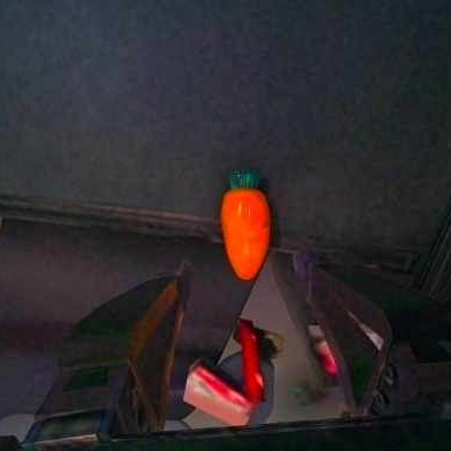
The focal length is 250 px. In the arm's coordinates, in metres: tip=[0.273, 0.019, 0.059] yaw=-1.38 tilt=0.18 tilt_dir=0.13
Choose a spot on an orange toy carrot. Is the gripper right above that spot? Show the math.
Orange toy carrot: pixel (249, 254)
Spot straight below the gripper: (238, 239)
Offset right in the picture ≈ 0.008 m
Offset up in the picture ≈ -0.012 m
Picture right, in the arm's axes = (cos(yaw), sin(yaw)) = (cos(-1.38), sin(-1.38)) = (0.190, -0.982)
Picture up, in the arm's axes = (-sin(yaw), cos(yaw)) = (0.982, 0.190)
Move = offset right × picture right + offset up × picture up = 0.008 × (0.190, -0.982) + (-0.012) × (0.982, 0.190) = (-0.010, -0.010) m
New position = tip + move = (0.273, 0.019) + (-0.010, -0.010) = (0.263, 0.009) m
Length of the move = √((-0.010)² + (-0.010)²) = 0.014 m
Lined up (within 0.02 m)? 0.014 < 0.02, so yes
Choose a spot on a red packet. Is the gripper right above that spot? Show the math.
Red packet: pixel (251, 372)
Spot straight below the gripper: (238, 239)
Offset right in the picture ≈ 0.026 m
Offset up in the picture ≈ -0.351 m
Picture right, in the arm's axes = (cos(yaw), sin(yaw)) = (cos(-1.38), sin(-1.38)) = (0.190, -0.982)
Picture up, in the arm's axes = (-sin(yaw), cos(yaw)) = (0.982, 0.190)
Move = offset right × picture right + offset up × picture up = 0.026 × (0.190, -0.982) + (-0.351) × (0.982, 0.190) = (-0.340, -0.092) m
New position = tip + move = (0.273, 0.019) + (-0.340, -0.092) = (-0.067, -0.073) m
Length of the move = √((-0.340)² + (-0.092)²) = 0.352 m
Lined up (within 0.02 m)? 0.352 ≥ 0.02, so no
